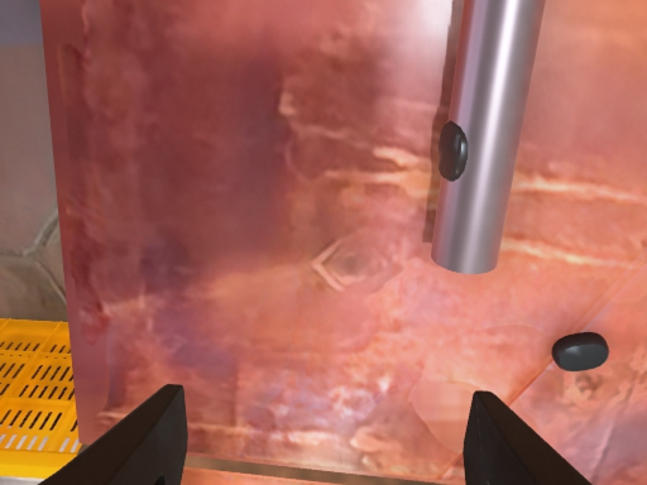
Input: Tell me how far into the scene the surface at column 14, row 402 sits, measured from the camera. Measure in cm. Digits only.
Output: 88.1
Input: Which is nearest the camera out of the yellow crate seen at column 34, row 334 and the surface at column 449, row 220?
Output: surface at column 449, row 220
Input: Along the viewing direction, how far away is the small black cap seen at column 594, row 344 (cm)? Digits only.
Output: 24.0
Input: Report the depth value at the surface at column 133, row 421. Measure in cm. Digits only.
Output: 9.3
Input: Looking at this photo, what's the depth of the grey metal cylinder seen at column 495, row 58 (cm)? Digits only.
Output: 18.1
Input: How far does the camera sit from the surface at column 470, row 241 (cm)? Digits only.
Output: 20.6
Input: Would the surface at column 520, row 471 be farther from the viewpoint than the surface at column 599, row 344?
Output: No.
